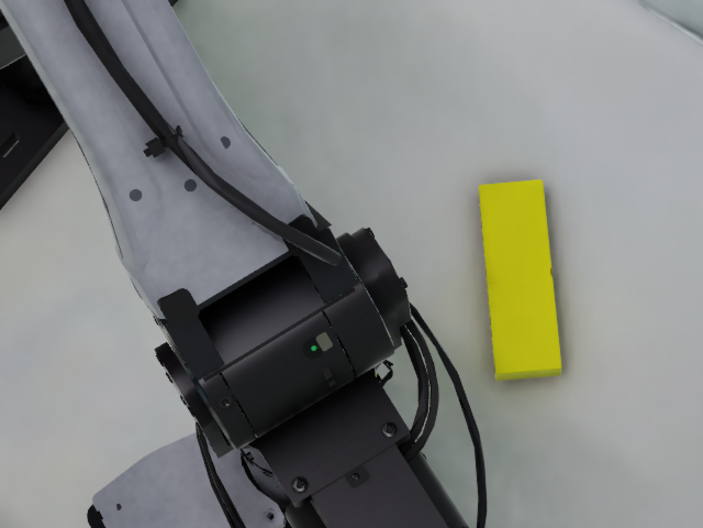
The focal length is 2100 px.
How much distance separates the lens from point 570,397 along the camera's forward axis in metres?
0.993

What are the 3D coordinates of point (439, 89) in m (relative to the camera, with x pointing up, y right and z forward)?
(0.087, 0.044, 1.050)

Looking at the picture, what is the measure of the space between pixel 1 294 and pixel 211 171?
37.7 centimetres

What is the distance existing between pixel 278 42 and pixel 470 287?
164mm

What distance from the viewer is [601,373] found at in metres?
0.996

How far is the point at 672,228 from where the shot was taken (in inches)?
40.04

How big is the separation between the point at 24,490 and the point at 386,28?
29.2 centimetres

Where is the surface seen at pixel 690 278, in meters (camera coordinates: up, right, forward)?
(-0.007, 0.162, 1.008)

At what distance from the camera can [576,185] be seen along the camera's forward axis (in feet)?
3.373

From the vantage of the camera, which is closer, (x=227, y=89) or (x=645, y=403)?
(x=645, y=403)

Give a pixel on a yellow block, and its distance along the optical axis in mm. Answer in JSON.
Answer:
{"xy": [531, 317], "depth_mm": 994}

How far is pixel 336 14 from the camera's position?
1.068 meters

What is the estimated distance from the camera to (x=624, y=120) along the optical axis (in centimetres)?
103.8

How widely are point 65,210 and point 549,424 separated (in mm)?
262

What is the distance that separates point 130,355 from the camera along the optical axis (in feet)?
3.331

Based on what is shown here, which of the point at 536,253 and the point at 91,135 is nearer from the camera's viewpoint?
the point at 91,135

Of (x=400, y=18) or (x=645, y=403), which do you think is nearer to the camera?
(x=645, y=403)

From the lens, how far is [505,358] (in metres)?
0.988
